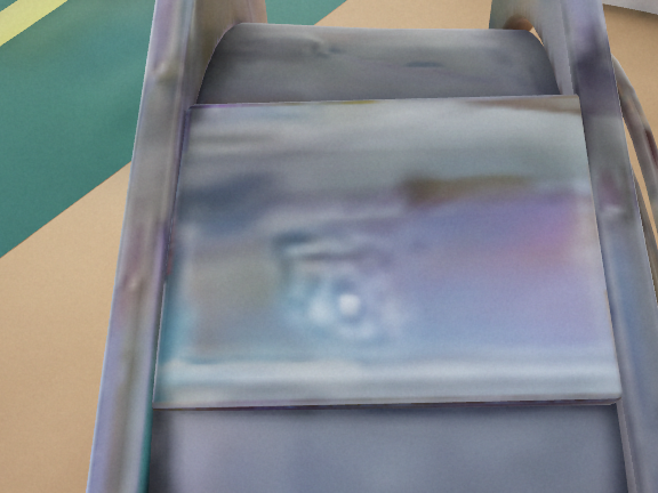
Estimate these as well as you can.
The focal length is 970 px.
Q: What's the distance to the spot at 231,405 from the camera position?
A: 65 millimeters
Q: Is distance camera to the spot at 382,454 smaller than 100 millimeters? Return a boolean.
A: True
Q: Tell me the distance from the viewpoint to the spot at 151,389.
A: 65 millimeters
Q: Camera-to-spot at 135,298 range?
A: 68 millimeters
